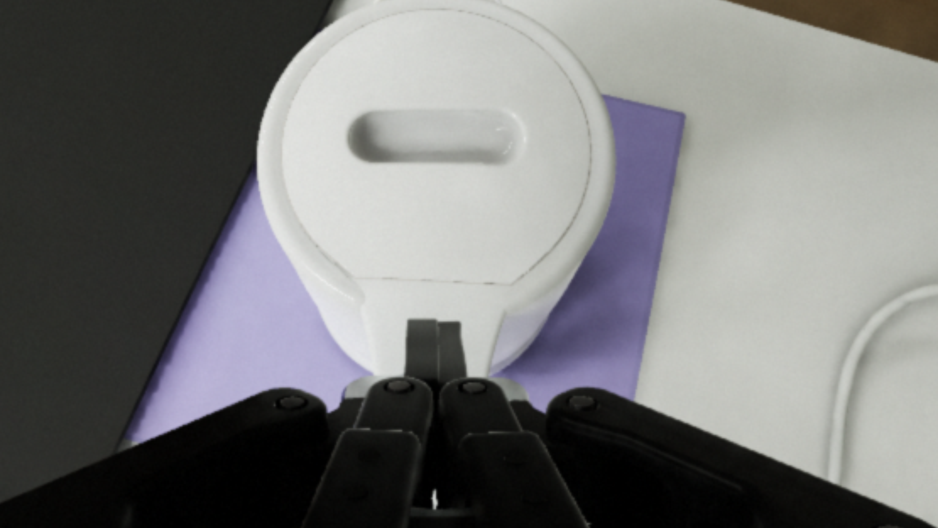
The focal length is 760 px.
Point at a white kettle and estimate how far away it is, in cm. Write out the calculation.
Location: (369, 175)
Endpoints: (316, 36), (554, 304)
Size in the image = sqrt((554 - 316)^2 + (304 - 36)^2) = 358 px
Physical size: about 12.5 cm
Depth = focal length * physical size / size in the image = 760 * 12.5 / 358 = 26.5 cm
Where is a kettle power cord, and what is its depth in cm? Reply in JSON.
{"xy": [879, 319], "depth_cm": 40.1}
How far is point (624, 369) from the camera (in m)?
0.409
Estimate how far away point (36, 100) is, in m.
0.448
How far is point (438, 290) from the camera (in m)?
0.243
